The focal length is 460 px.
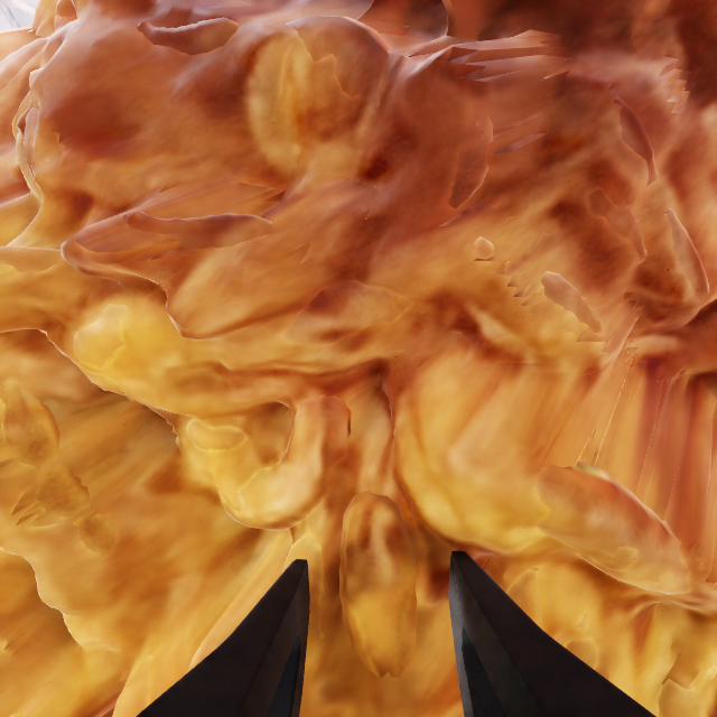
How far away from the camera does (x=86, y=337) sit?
0.353 feet

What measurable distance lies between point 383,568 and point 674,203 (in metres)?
0.150

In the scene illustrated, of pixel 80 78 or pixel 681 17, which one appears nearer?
pixel 80 78

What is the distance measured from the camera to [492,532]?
0.100 m

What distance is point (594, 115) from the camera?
0.132 metres

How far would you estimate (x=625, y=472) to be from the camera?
11.6 centimetres

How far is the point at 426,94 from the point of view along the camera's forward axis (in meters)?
0.092

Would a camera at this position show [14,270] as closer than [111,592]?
Yes

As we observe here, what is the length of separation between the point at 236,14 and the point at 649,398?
0.562ft

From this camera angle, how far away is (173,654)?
120mm

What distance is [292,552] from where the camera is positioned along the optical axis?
117mm

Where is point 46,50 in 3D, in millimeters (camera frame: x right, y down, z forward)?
(-99, -98, 148)

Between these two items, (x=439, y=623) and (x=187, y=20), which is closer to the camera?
(x=439, y=623)

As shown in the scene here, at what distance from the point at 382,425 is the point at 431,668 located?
57 millimetres

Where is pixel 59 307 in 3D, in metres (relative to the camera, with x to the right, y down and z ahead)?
(-0.068, -0.012, 0.106)

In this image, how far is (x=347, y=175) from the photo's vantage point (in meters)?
0.120

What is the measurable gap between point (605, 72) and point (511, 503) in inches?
5.12
